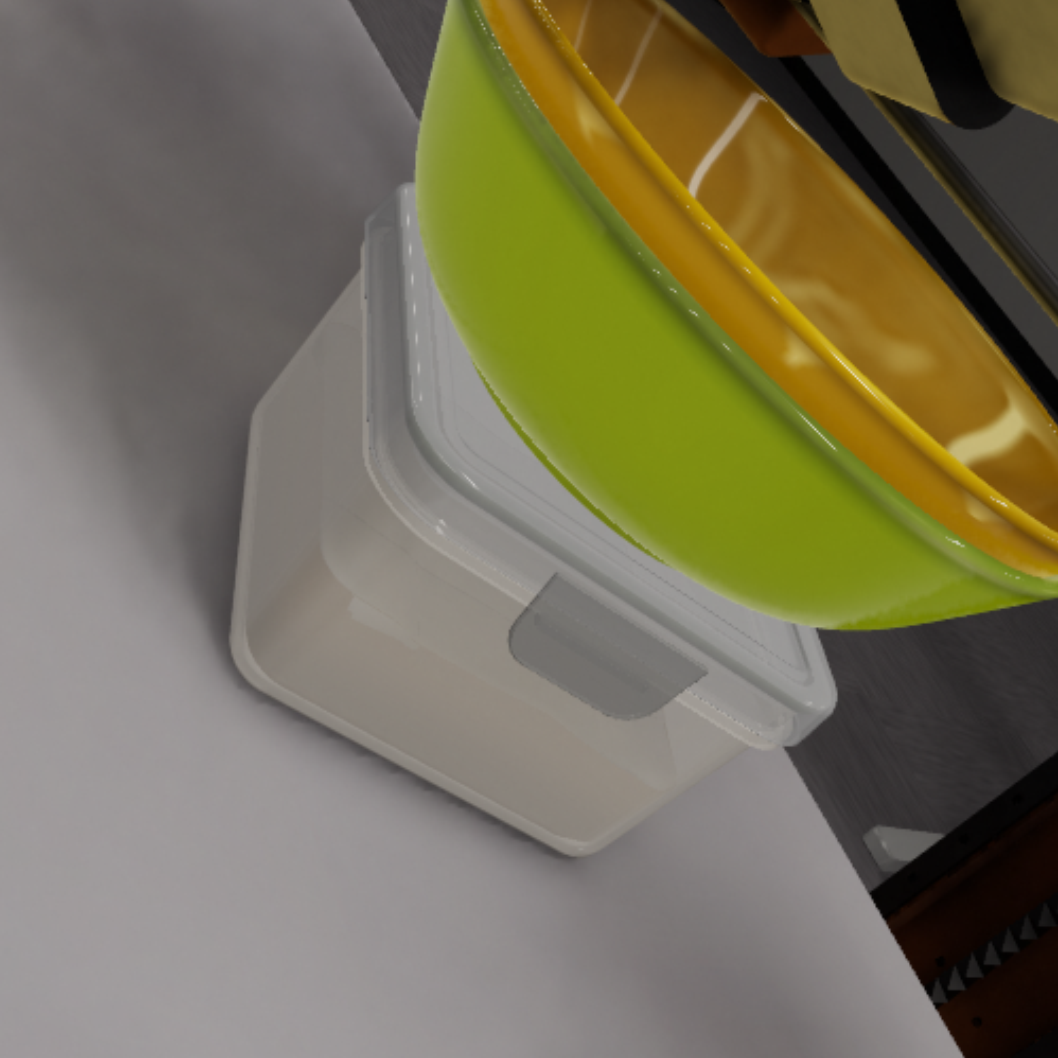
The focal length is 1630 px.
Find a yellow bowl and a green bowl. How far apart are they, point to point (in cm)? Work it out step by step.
Yellow bowl: pixel (887, 359), depth ≈ 34.2 cm
Green bowl: pixel (749, 537), depth ≈ 23.9 cm
Difference across the image ≈ 5.1 cm
Depth difference = 34.2 − 23.9 = 10.3 cm
Total distance = √(difference across the image² + depth difference²) = √(5.1² + 10.3²) = 11.5 cm
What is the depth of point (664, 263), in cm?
21.9
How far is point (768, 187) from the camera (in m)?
0.348
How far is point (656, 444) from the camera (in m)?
0.232
